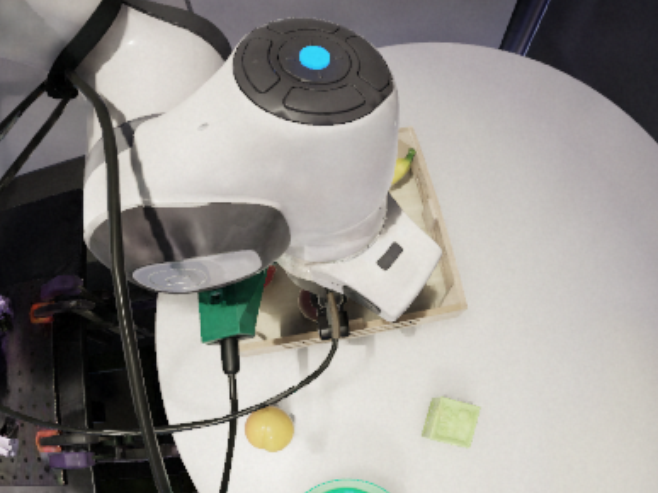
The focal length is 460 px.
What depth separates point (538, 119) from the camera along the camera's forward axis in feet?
2.420

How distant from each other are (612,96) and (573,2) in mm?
323

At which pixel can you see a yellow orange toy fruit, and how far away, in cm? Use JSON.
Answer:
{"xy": [276, 437], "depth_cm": 50.9}

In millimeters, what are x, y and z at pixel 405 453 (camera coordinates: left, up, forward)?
(-102, -266, 548)

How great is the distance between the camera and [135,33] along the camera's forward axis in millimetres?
229

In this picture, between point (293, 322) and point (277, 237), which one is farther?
point (293, 322)

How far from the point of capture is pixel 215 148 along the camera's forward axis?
18.9cm

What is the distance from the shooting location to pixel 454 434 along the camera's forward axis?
0.509 metres

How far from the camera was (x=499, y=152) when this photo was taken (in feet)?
2.332

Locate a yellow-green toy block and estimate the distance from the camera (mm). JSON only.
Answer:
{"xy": [451, 419], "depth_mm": 514}

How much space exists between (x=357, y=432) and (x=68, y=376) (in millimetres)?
406

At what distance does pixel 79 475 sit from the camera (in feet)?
1.639

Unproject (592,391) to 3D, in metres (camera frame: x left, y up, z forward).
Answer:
(-0.387, -0.202, 0.571)

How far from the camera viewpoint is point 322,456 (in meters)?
0.548

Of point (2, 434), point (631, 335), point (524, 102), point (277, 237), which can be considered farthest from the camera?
point (524, 102)

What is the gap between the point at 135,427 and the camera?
123.7 cm

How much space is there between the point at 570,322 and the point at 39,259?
2.656ft

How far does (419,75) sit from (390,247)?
0.565m

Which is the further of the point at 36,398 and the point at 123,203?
the point at 36,398
